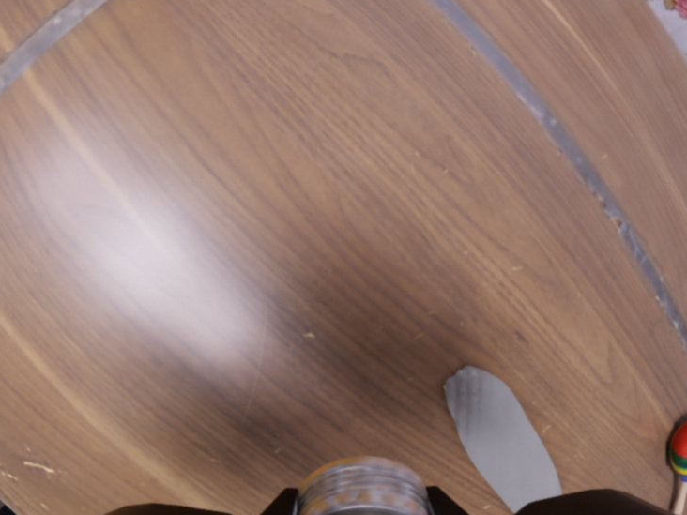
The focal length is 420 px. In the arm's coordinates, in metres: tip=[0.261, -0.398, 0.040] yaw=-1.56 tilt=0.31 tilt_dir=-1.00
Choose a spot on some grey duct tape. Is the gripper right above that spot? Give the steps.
Grey duct tape: pixel (472, 406)
Going straight down, the gripper lands at: (297, 390)
Error right in the image: about 0.115 m
Error up in the image: about -0.024 m
Image right, in the arm's axes = (cos(yaw), sin(yaw)) = (cos(-1.56), sin(-1.56)) = (0.011, -1.000)
Image up, in the arm's axes = (-sin(yaw), cos(yaw)) = (1.000, 0.011)
Move = error right * image right + error up * image up = 0.115 * (0.011, -1.000) + (-0.024) * (1.000, 0.011) = (-0.023, -0.115) m
Goal = tip + move = (0.261, -0.398) + (-0.023, -0.115) = (0.238, -0.513) m
Length of the move = sqrt((-0.023)^2 + (-0.115)^2) = 0.117 m
Lined up (within 0.02 m)? 0.117 >= 0.02, so no
